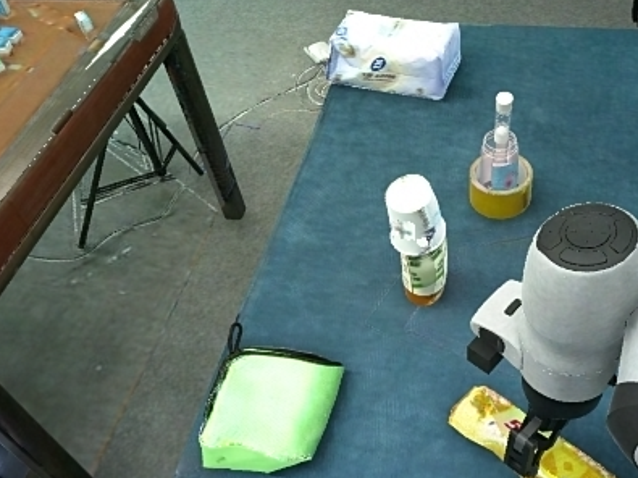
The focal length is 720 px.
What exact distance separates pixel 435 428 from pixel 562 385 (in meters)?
0.298

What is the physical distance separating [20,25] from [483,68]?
1096 millimetres

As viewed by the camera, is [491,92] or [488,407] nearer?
[488,407]

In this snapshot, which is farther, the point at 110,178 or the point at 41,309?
the point at 110,178

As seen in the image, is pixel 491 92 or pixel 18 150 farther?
pixel 18 150

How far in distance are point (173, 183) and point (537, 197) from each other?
1.546 m

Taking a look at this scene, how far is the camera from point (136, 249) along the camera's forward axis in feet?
7.300

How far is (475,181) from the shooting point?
3.442 ft

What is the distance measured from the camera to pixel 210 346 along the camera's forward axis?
76.68 inches

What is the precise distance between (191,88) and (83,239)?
67.0 centimetres

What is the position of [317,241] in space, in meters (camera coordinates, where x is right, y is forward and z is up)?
(-0.002, 1.096, -0.003)

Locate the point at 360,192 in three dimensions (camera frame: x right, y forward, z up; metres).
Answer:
(0.067, 1.147, 0.074)

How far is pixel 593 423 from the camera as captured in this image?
2.756ft

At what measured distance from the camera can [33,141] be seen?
4.477 ft

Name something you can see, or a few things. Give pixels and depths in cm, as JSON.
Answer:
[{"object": "bottle", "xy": [422, 273], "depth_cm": 93.0}, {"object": "white cup", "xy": [415, 223], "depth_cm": 85.3}, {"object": "light green pouch", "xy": [244, 406], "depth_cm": 88.6}]

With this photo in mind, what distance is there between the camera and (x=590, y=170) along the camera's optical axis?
109.8 cm

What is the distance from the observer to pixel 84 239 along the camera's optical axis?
223.8 cm

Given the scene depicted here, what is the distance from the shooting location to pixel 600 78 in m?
1.232
